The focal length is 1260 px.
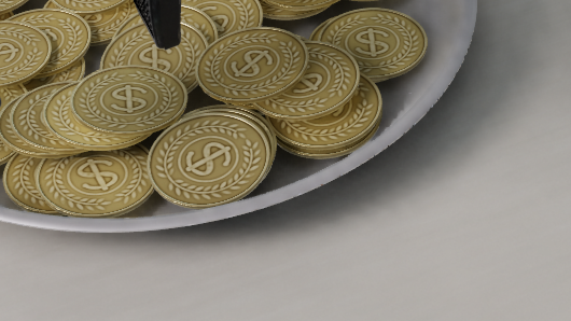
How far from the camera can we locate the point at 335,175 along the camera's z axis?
334 mm

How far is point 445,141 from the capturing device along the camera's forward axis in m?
0.367

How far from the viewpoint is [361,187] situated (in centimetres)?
35.6

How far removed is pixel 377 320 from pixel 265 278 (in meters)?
0.032

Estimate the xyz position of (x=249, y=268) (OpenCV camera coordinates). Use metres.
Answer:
(-0.010, 0.029, 0.337)

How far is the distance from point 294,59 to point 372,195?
0.162ft

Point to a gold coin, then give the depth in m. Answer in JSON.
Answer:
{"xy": [204, 158], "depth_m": 0.350}

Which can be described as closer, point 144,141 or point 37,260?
point 37,260

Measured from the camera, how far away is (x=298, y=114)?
36.0 centimetres

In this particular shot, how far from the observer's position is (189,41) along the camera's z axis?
0.390 metres

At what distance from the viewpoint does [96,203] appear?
347 millimetres

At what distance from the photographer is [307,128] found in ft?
1.187

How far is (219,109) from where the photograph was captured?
0.364 m

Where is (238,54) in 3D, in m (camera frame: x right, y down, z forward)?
(-0.014, -0.032, 0.380)

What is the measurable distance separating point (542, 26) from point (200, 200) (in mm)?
133

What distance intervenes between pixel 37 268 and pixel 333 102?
0.094 meters
